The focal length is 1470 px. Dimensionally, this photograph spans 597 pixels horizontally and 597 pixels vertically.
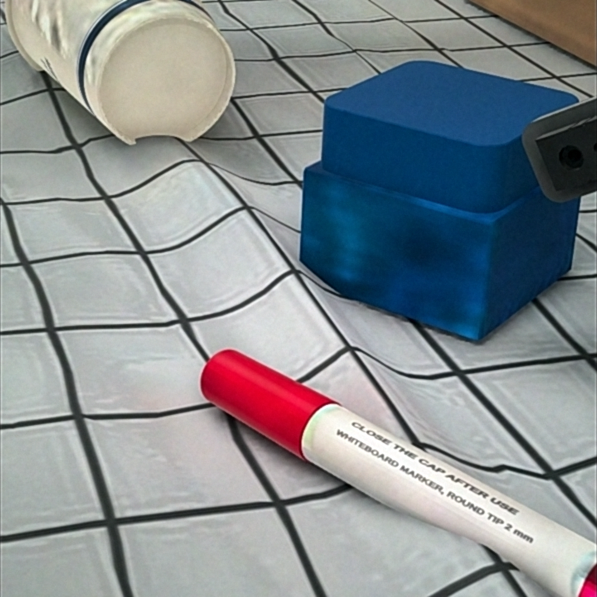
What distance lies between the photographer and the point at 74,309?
42.6 cm

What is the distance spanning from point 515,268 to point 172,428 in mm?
117

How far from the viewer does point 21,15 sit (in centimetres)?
57.0

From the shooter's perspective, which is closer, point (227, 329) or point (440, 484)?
point (440, 484)

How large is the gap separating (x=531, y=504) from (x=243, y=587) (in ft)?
0.249

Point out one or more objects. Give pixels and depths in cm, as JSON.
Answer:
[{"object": "small blue box", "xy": [418, 207], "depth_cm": 41.3}]

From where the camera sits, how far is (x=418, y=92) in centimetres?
43.6

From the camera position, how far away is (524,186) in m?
0.418

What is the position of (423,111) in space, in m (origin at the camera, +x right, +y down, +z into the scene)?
(0.036, -0.054, 0.420)

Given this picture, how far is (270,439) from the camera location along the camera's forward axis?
0.368 m

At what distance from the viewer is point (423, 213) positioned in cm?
41.3

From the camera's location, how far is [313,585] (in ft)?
1.037

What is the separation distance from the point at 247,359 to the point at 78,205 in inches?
5.85

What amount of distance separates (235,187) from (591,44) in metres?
0.245

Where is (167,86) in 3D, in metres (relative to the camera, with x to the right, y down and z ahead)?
(-0.048, -0.077, 0.535)

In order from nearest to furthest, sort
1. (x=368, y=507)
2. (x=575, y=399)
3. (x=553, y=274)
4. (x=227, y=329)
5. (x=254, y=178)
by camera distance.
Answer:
1. (x=368, y=507)
2. (x=575, y=399)
3. (x=227, y=329)
4. (x=553, y=274)
5. (x=254, y=178)

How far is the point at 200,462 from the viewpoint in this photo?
0.358m

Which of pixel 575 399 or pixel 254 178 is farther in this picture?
pixel 254 178
